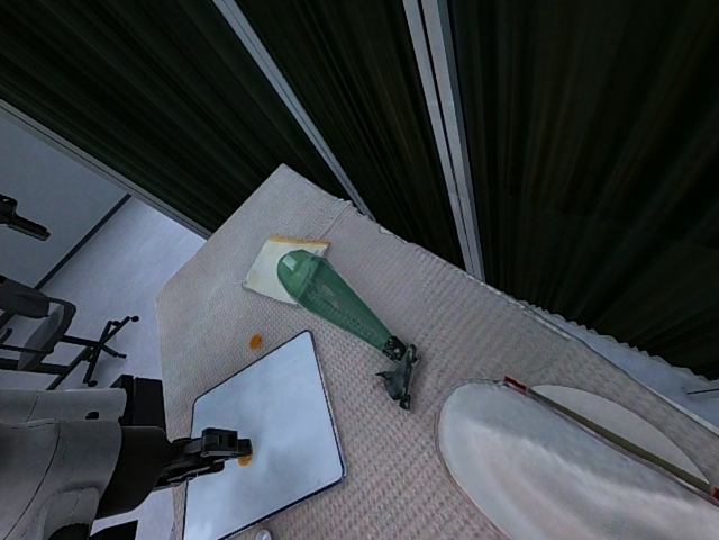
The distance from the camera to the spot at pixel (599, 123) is 308 mm.
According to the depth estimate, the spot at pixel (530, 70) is 305 mm from the camera.
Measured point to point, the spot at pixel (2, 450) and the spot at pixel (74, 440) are 38 mm apart.
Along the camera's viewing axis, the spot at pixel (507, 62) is 313 mm out.
